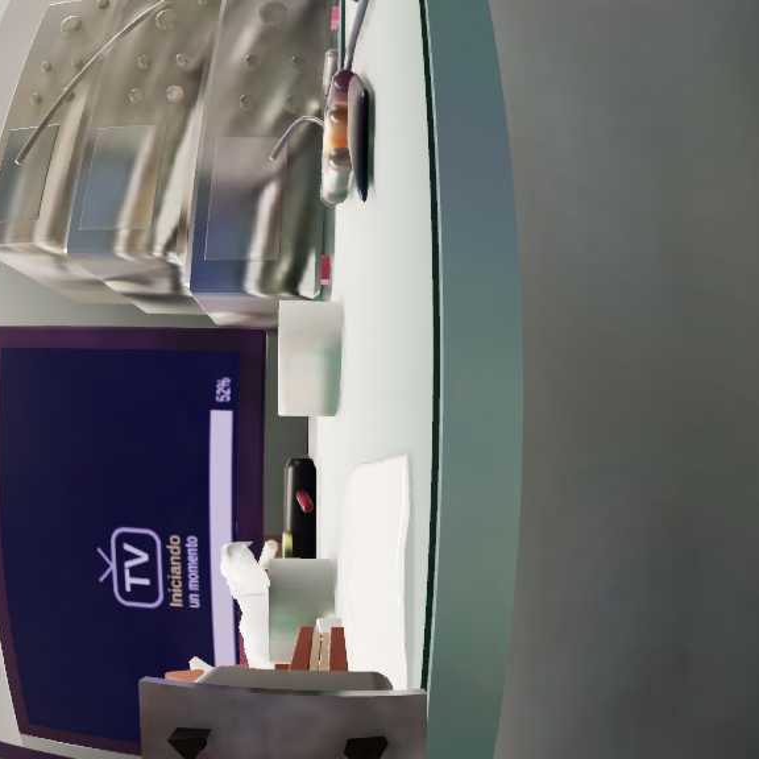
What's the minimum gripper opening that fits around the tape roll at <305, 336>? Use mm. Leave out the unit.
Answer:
43
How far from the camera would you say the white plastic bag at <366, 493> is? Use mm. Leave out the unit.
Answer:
191
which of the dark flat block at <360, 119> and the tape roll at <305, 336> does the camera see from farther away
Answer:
tape roll
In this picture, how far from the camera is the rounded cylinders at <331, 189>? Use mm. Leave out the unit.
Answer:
317
